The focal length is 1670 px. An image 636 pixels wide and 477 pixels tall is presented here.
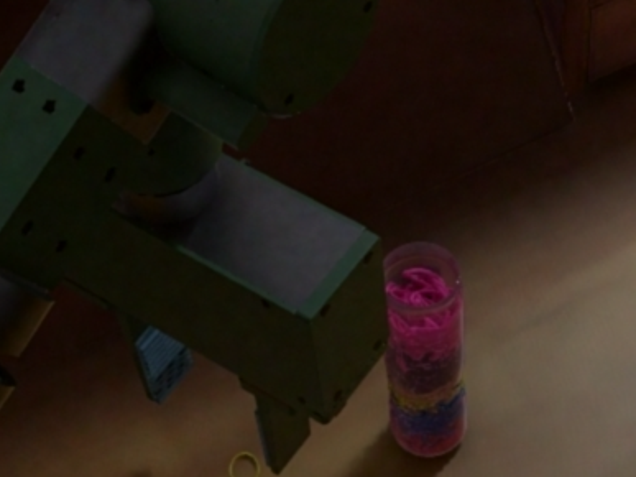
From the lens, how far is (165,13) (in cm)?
45.3

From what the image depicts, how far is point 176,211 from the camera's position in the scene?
585mm

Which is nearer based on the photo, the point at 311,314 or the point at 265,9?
the point at 265,9

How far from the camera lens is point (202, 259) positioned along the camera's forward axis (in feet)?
1.901

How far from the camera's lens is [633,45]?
0.884 m

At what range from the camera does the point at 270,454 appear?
2.292ft

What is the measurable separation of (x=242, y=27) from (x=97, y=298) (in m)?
0.255

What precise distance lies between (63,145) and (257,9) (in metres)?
0.066

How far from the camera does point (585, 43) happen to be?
34.21 inches

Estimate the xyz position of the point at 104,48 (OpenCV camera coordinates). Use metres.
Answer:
(-0.058, -0.051, 0.456)

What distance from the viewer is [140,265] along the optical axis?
613 mm

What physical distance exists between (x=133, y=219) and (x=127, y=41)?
14.5 cm

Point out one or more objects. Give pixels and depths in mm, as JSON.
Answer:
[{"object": "plastic bottle", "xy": [410, 362], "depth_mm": 698}]

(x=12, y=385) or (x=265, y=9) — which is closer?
(x=265, y=9)

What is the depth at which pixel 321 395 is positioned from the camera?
1.963 ft

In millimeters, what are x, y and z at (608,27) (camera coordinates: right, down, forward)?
(152, -110, 862)

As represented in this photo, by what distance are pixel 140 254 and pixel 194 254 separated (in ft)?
0.106

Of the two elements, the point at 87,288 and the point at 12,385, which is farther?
the point at 87,288
